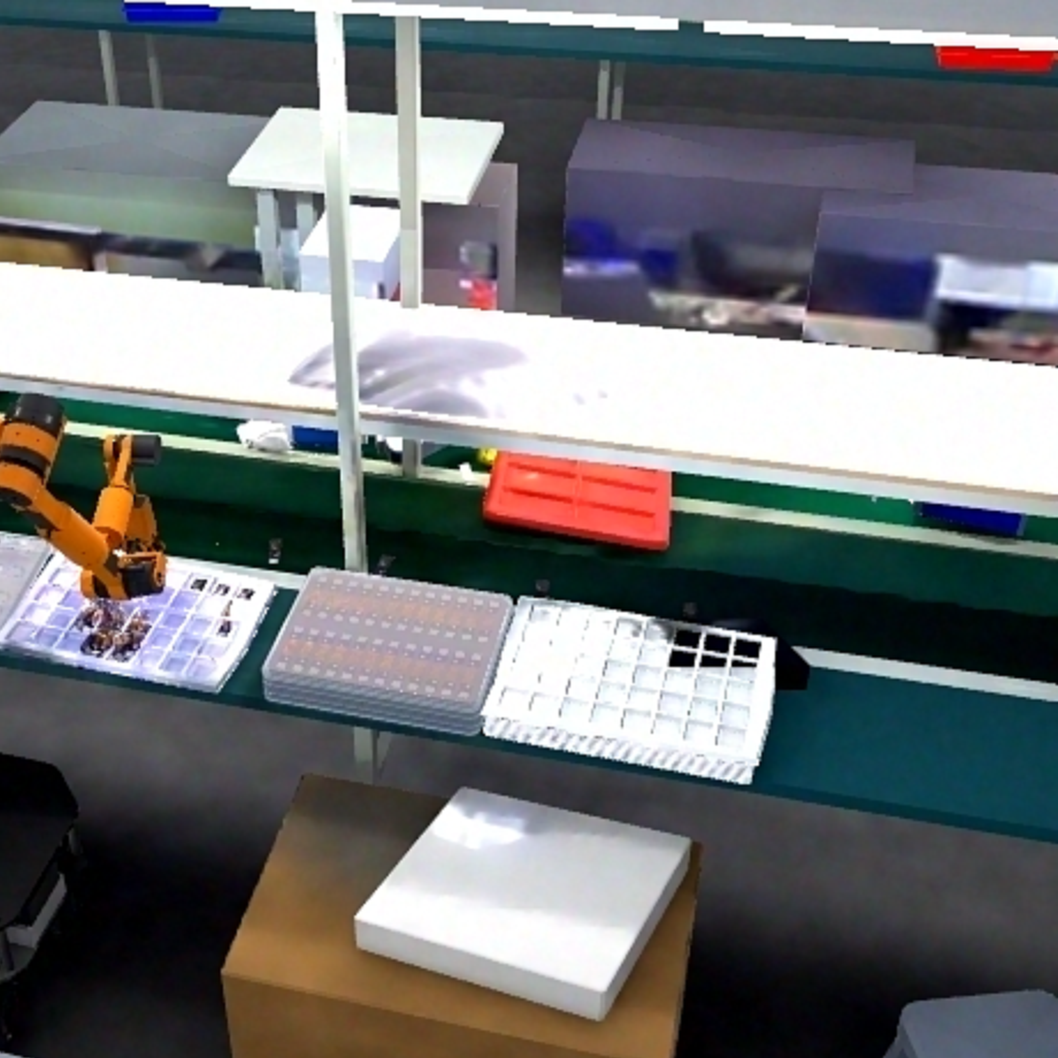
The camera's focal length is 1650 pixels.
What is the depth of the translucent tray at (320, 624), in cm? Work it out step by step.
Actual size ≈ 40.2 cm
Opposite edges: (287, 617), (496, 652)
Apparent size = √((496 − 287)² + (652 − 617)²) = 212 px
Depth = focal length × actual size / apparent size = 1650 × 40.2 / 212 = 312.9 cm
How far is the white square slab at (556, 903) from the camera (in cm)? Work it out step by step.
Actual size ≈ 44.3 cm
Opposite edges: (405, 857), (652, 932)
Apparent size = √((652 − 405)² + (932 − 857)²) = 258 px
Depth = focal length × actual size / apparent size = 1650 × 44.3 / 258 = 283.3 cm
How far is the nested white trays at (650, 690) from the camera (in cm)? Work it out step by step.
Actual size ≈ 48.7 cm
Opposite edges: (499, 662), (772, 713)
Apparent size = √((772 − 499)² + (713 − 662)²) = 278 px
Depth = focal length × actual size / apparent size = 1650 × 48.7 / 278 = 289.0 cm
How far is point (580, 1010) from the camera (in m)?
2.726
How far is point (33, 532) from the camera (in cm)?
352.4
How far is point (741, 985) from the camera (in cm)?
340.5
